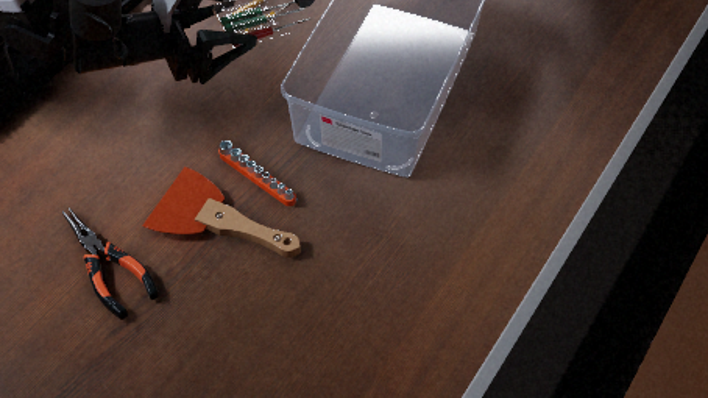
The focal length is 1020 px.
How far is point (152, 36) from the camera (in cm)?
116.4
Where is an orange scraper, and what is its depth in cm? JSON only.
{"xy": [195, 209], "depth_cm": 121.2}
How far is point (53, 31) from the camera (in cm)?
113.0
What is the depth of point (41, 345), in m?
1.104
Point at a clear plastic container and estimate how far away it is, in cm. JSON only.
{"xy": [339, 103], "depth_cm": 134.6}
